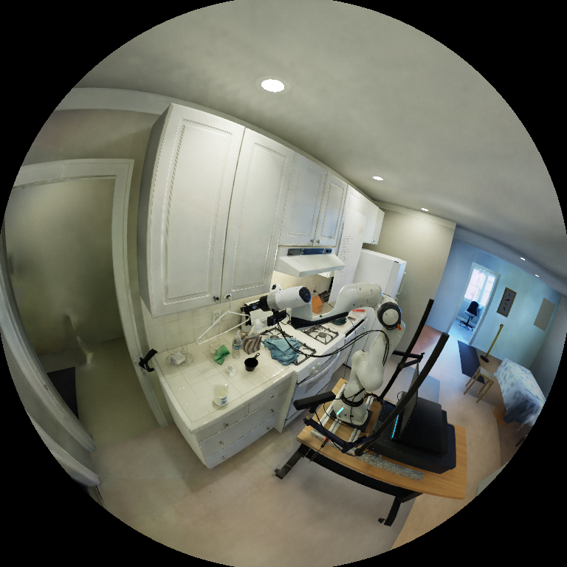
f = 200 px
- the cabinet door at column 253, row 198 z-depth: 92.6 centimeters
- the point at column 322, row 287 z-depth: 256.3 centimeters
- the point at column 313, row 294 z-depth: 243.1 centimeters
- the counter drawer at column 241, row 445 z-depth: 117.4 centimeters
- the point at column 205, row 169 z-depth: 68.6 centimeters
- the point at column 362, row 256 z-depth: 232.9 centimeters
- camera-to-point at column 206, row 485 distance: 88.3 centimeters
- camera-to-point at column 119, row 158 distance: 57.8 centimeters
